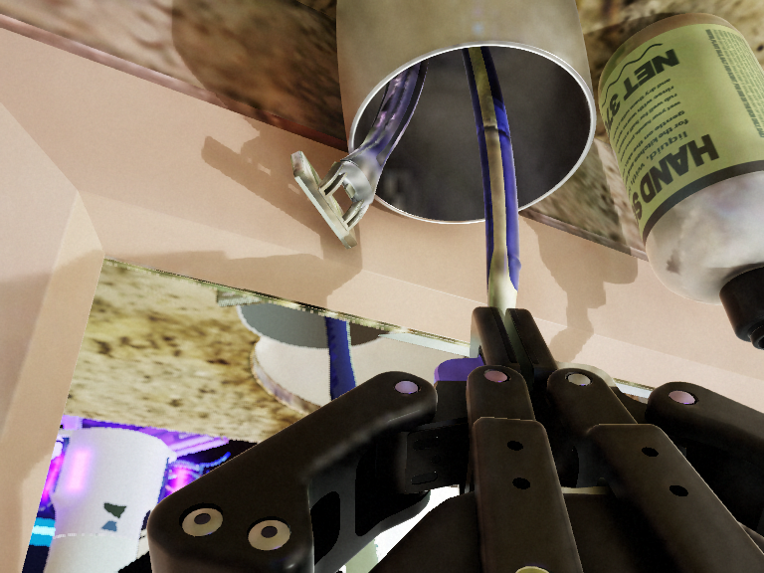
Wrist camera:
**Question:** What's the range from the camera to the razor?
**Answer:** 194 mm

**Question:** Which way to the razor from the tool tip, left or right?
**Answer:** Left

**Question:** need the TCP aimed at the razor, camera frame up or down?
**Answer:** Up

